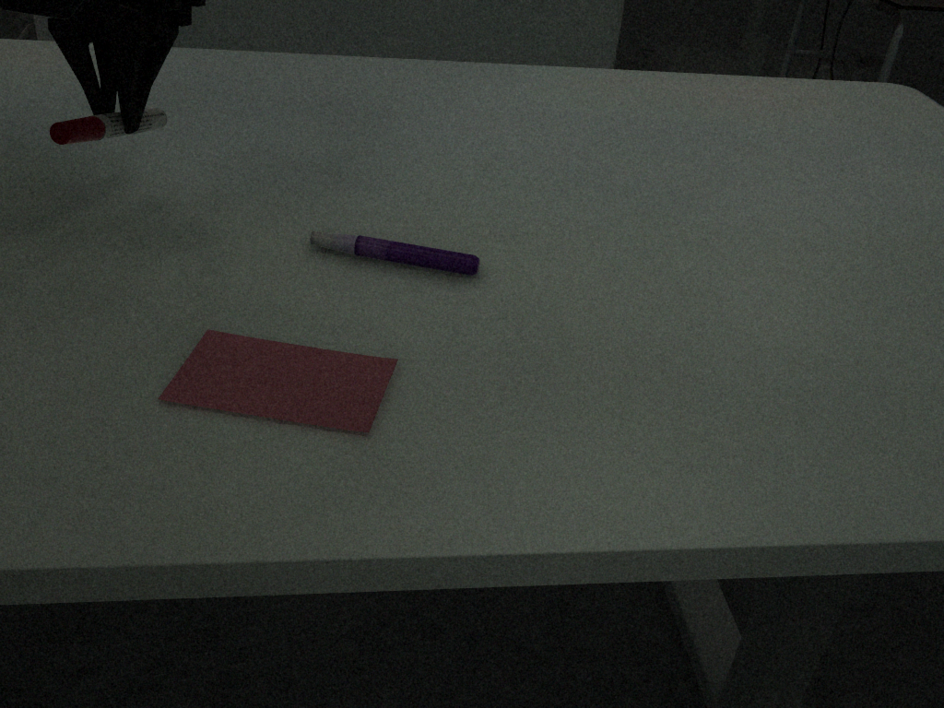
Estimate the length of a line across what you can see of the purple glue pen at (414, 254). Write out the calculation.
Actual size ≈ 9.3 cm
Opposite edges: (355, 244), (479, 266)
Size in pixels = √((479 - 355)² + (266 - 244)²) = 126 px
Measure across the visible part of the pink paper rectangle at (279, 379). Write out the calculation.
Actual size ≈ 12.3 cm
Opposite edges: (182, 364), (383, 396)
Size in pixels = √((383 - 182)² + (396 - 364)²) = 204 px
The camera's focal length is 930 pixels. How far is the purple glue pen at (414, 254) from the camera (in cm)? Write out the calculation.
Depth = focal length · actual size / size in pixels = 930 · 9.3 / 126 = 68.6 cm
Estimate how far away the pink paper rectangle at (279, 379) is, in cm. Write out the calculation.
Depth = focal length · actual size / size in pixels = 930 · 12.3 / 204 = 56.1 cm
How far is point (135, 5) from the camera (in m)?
0.629
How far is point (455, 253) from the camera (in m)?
0.677
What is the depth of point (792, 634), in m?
1.114
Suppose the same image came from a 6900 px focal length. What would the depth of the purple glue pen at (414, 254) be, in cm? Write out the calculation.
Depth = focal length · actual size / size in pixels = 6900 · 9.3 / 126 = 509.3 cm
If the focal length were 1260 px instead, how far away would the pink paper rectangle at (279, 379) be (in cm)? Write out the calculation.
Depth = focal length · actual size / size in pixels = 1260 · 12.3 / 204 = 76.0 cm
